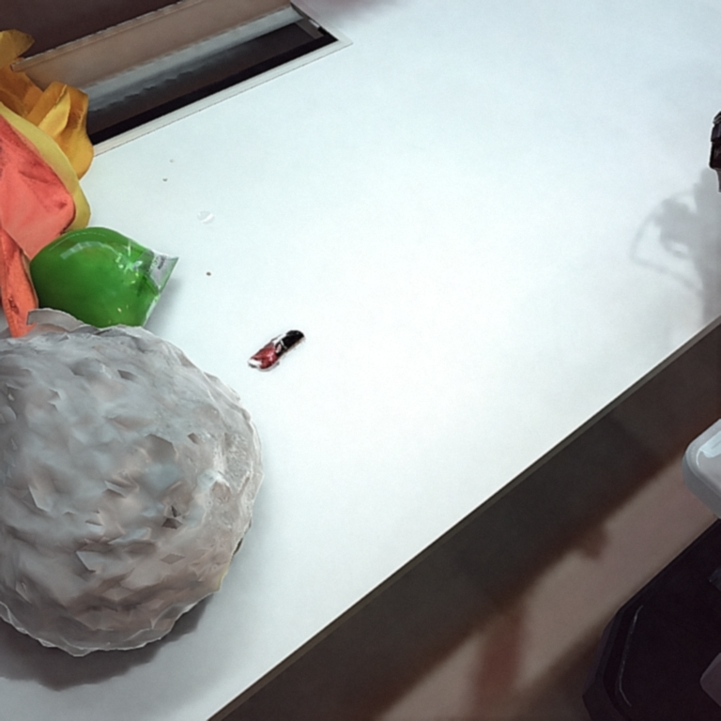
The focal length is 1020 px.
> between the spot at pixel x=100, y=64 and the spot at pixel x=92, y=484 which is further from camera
the spot at pixel x=100, y=64
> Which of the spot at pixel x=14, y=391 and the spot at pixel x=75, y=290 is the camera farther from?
the spot at pixel x=75, y=290
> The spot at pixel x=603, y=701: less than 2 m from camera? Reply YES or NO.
YES
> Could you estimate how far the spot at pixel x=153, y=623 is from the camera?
0.707 m
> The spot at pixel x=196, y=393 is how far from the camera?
0.771 m
